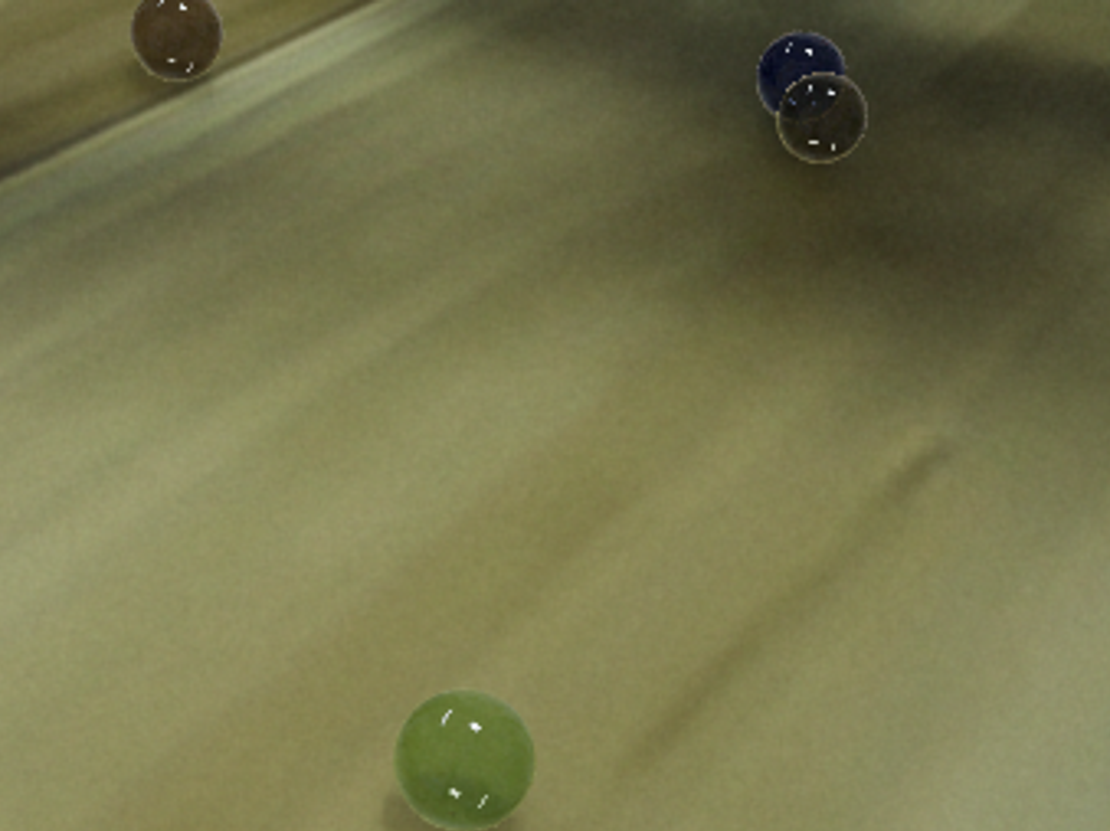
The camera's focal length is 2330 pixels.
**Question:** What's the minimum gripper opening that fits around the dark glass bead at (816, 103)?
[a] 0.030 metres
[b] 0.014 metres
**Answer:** b

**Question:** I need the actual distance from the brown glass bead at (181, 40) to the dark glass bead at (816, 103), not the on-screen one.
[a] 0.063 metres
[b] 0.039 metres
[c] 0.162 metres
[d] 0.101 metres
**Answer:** d

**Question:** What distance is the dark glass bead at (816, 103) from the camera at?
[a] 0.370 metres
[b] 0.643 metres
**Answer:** a

